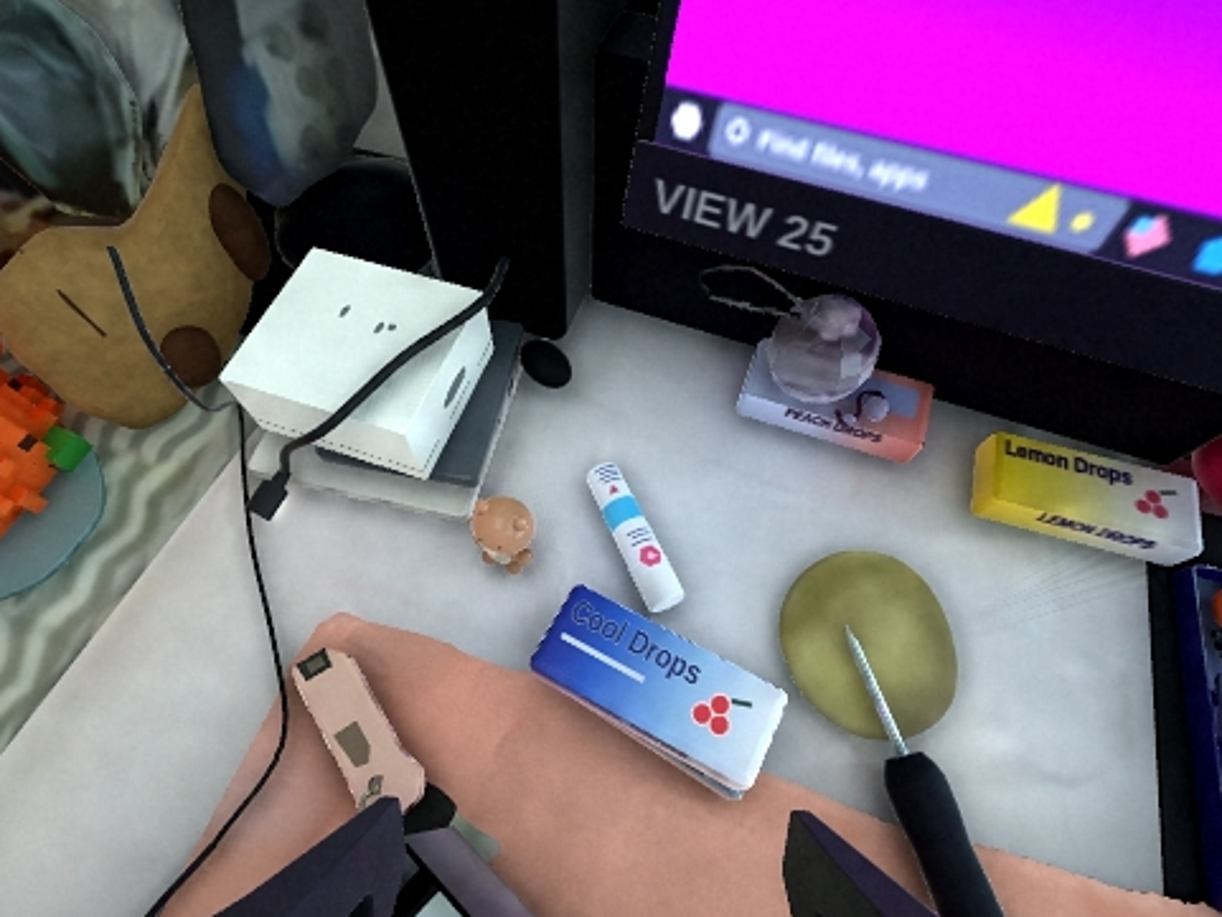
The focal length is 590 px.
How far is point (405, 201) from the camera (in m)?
0.303
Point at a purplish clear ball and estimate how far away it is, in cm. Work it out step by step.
Location: (849, 339)
Edges: (803, 329), (859, 385)
Size in the image = √((859 - 803)² + (385 - 329)²) = 79 px
True size ≈ 3.5 cm
Distance from the camera = focal length · true size / size in the image = 590 · 3.5 / 79 = 26.1 cm
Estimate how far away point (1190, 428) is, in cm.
25.5
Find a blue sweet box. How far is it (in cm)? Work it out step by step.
Location: (598, 636)
Edges: (549, 627), (769, 746)
Size in the image = √((769 - 549)² + (746 - 627)²) = 250 px
True size ≈ 8.7 cm
Distance from the camera = focal length · true size / size in the image = 590 · 8.7 / 250 = 20.5 cm
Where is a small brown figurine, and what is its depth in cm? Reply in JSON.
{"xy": [496, 537], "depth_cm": 23.1}
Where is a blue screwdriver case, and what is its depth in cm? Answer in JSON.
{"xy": [1192, 610], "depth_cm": 24.4}
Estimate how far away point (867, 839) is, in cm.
21.9
